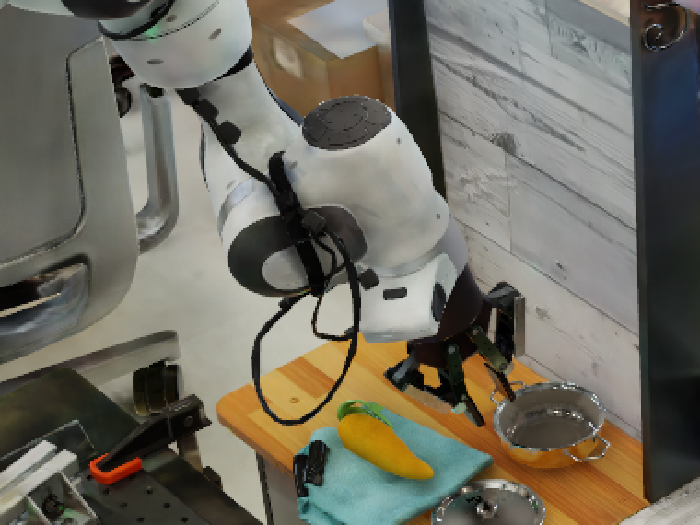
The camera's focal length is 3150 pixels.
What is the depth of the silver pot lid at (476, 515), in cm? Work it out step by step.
Physical size ≈ 9.9 cm
Opposite edges: (431, 515), (544, 515)
Size in the image = 544 − 431 = 113 px
Distance = focal length × physical size ÷ size in the image = 3150 × 9.9 ÷ 113 = 276.0 cm
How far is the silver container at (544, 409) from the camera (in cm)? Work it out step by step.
Physical size ≈ 9.8 cm
Opposite edges: (493, 424), (602, 424)
Size in the image = 602 − 493 = 109 px
Distance = focal length × physical size ÷ size in the image = 3150 × 9.8 ÷ 109 = 283.2 cm
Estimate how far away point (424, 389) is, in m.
2.662
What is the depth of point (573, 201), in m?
2.710
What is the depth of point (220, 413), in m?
2.883
